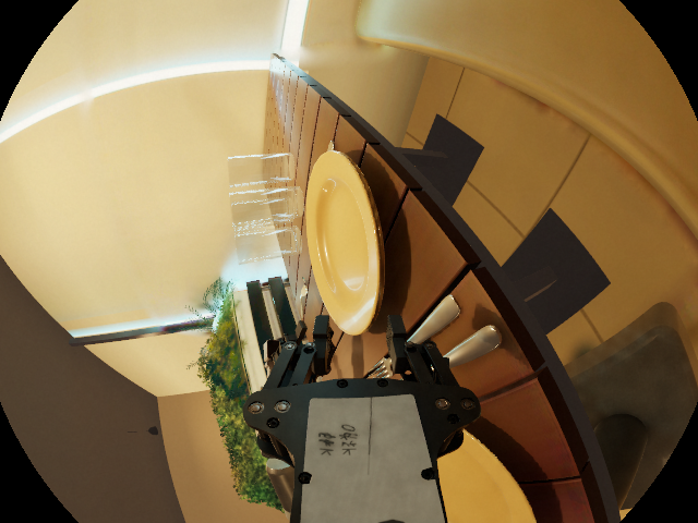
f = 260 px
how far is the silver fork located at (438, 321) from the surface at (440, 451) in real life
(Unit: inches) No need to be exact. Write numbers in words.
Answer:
five inches
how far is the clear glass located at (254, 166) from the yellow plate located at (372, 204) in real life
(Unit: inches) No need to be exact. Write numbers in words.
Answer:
sixteen inches
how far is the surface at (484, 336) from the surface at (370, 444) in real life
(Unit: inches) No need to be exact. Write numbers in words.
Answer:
four inches
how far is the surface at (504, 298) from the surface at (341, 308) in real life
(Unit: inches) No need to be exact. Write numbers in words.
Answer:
nine inches
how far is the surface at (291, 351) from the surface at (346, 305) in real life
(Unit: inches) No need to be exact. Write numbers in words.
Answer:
eight inches
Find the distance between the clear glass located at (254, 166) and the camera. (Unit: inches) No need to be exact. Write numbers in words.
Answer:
twenty inches
